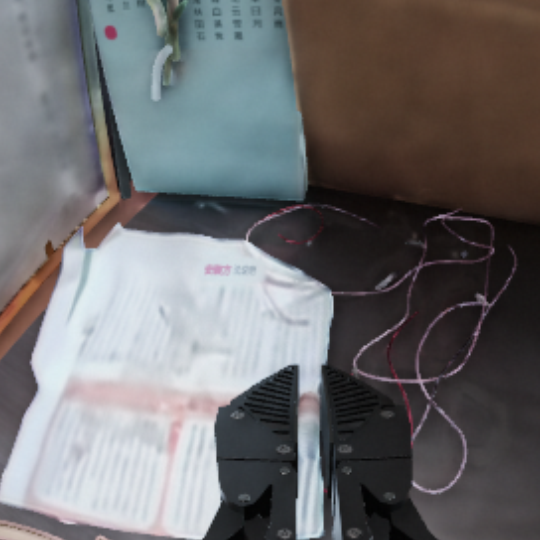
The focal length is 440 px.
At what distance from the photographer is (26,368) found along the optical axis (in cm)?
23.6

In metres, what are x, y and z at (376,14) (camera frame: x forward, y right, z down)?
(0.193, 0.053, -0.129)

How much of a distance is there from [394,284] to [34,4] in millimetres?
295

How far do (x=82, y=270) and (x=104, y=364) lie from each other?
0.074 metres

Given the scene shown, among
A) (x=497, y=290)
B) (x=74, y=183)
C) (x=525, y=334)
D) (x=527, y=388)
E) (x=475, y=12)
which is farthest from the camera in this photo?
(x=74, y=183)

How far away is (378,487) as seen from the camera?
0.110m

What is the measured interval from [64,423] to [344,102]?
0.247 meters

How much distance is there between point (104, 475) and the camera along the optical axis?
0.189 m

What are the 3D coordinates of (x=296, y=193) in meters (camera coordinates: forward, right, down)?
(0.334, 0.020, -0.058)

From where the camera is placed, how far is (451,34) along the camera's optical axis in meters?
0.189

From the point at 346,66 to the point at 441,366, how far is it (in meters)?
0.179

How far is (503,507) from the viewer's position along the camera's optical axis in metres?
0.169

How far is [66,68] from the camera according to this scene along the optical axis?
27.4 centimetres

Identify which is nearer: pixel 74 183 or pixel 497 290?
pixel 497 290

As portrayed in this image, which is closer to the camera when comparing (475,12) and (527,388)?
(475,12)

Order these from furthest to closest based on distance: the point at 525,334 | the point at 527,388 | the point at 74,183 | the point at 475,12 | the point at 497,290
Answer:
the point at 74,183, the point at 497,290, the point at 525,334, the point at 527,388, the point at 475,12

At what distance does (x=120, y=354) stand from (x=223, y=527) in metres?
0.154

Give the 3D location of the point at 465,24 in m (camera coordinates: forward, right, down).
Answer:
(0.181, 0.097, -0.121)

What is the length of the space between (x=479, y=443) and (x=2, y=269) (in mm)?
321

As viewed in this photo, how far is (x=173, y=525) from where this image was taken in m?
0.172

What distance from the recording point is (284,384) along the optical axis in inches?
7.16

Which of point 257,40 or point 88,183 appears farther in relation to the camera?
point 88,183

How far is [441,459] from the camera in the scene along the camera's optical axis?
0.627ft
